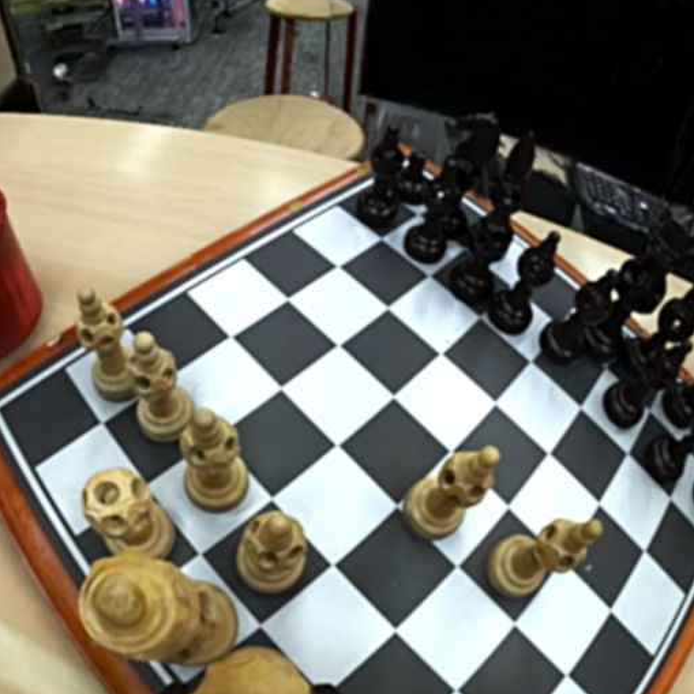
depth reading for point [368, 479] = 22 cm
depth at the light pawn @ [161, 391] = 18 cm
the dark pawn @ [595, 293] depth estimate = 23 cm
